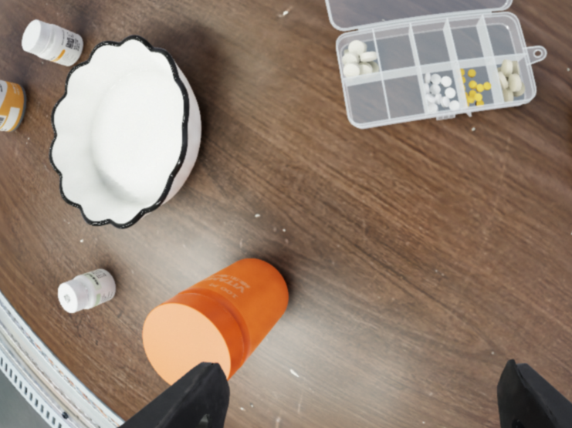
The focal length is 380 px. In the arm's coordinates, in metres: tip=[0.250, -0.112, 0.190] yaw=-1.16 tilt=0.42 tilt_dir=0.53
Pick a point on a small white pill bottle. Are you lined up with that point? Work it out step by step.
Small white pill bottle: at (103, 292)
Going straight down, the gripper lands at: (379, 258)
Gap right in the picture: about -0.225 m
Gap up in the picture: about -0.035 m
Picture right, in the arm's axes = (cos(yaw), sin(yaw)) = (cos(-1.16), sin(-1.16)) = (0.399, -0.917)
Picture up, in the arm's axes = (-sin(yaw), cos(yaw)) = (0.917, 0.399)
Move = gap right * picture right + gap up * picture up = -0.225 * (0.399, -0.917) + (-0.035) * (0.917, 0.399) = (-0.122, 0.192) m
Goal = tip + move = (0.250, -0.112) + (-0.122, 0.192) = (0.128, 0.080) m
Distance to move = sqrt((-0.122)^2 + 0.192^2) = 0.227 m
Lined up (within 0.02 m)? 0.227 >= 0.02, so no
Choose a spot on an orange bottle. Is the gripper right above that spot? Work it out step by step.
Orange bottle: at (249, 279)
Going straight down, the gripper lands at: (379, 258)
Gap right in the picture: about -0.076 m
Gap up in the picture: about -0.005 m
Picture right, in the arm's axes = (cos(yaw), sin(yaw)) = (cos(-1.16), sin(-1.16)) = (0.399, -0.917)
Picture up, in the arm's axes = (-sin(yaw), cos(yaw)) = (0.917, 0.399)
Move = gap right * picture right + gap up * picture up = -0.076 * (0.399, -0.917) + (-0.005) * (0.917, 0.399) = (-0.035, 0.068) m
Goal = tip + move = (0.250, -0.112) + (-0.035, 0.068) = (0.215, -0.044) m
Distance to move = sqrt((-0.035)^2 + 0.068^2) = 0.076 m
Lined up (within 0.02 m)? 0.076 >= 0.02, so no
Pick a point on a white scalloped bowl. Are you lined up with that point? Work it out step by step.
White scalloped bowl: at (106, 127)
Going straight down, the gripper lands at: (379, 258)
Gap right in the picture: about -0.223 m
Gap up in the picture: about 0.102 m
Picture right, in the arm's axes = (cos(yaw), sin(yaw)) = (cos(-1.16), sin(-1.16)) = (0.399, -0.917)
Picture up, in the arm's axes = (-sin(yaw), cos(yaw)) = (0.917, 0.399)
Move = gap right * picture right + gap up * picture up = -0.223 * (0.399, -0.917) + 0.102 * (0.917, 0.399) = (0.005, 0.245) m
Goal = tip + move = (0.250, -0.112) + (0.005, 0.245) = (0.255, 0.133) m
Distance to move = sqrt(0.005^2 + 0.245^2) = 0.245 m
Lined up (within 0.02 m)? 0.245 >= 0.02, so no
